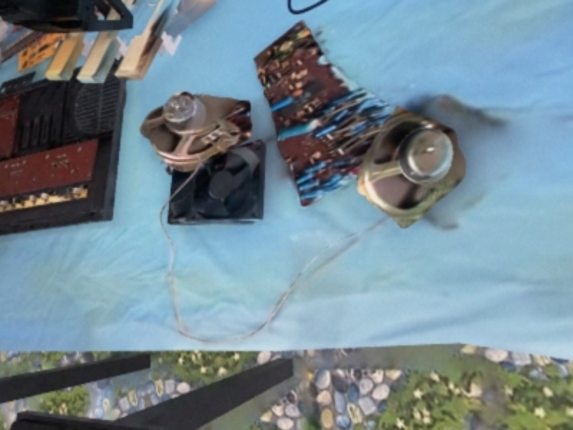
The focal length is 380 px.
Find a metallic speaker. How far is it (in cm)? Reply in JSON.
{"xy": [217, 115], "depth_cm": 42.4}
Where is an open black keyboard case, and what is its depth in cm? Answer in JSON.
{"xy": [58, 161], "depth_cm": 50.2}
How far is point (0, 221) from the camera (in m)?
0.53
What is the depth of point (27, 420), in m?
0.45
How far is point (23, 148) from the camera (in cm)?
57.0
